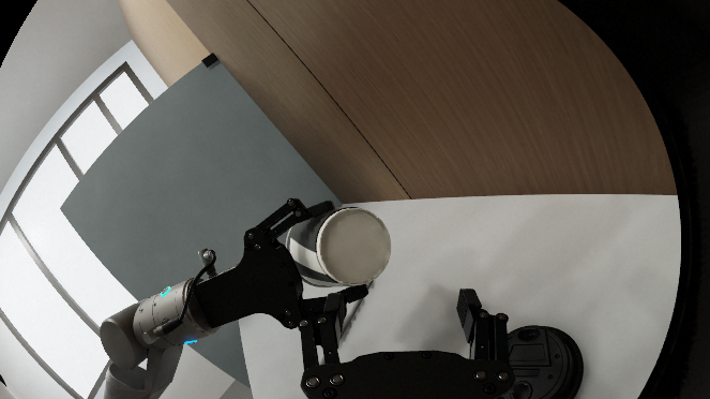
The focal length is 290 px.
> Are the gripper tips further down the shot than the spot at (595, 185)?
yes
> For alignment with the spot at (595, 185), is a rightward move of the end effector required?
yes
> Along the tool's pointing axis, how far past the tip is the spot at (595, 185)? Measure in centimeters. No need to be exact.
13
